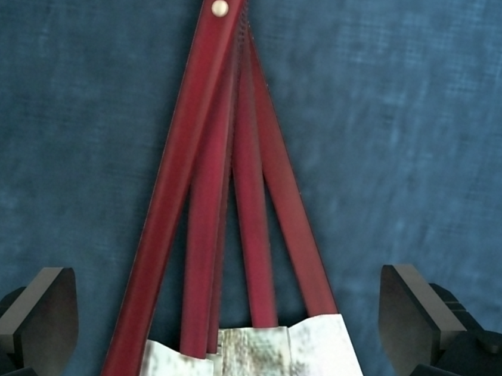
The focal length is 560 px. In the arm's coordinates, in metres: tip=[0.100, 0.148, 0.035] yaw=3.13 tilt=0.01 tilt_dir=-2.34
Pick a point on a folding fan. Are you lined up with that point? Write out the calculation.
Folding fan: at (231, 102)
Spot straight below the gripper: (227, 227)
Offset right in the picture ≈ 0.001 m
Offset up in the picture ≈ 0.048 m
Picture right, in the arm's axes = (cos(yaw), sin(yaw)) = (cos(3.13), sin(3.13)) = (-1.000, 0.012)
Picture up, in the arm's axes = (-sin(yaw), cos(yaw)) = (-0.012, -1.000)
Move = offset right × picture right + offset up × picture up = 0.001 × (-1.000, 0.012) + 0.048 × (-0.012, -1.000) = (-0.002, -0.048) m
New position = tip + move = (0.100, 0.148) + (-0.002, -0.048) = (0.098, 0.100) m
Length of the move = √((-0.002)² + (-0.048)²) = 0.048 m
Lined up (within 0.02 m)? 0.048 ≥ 0.02, so no
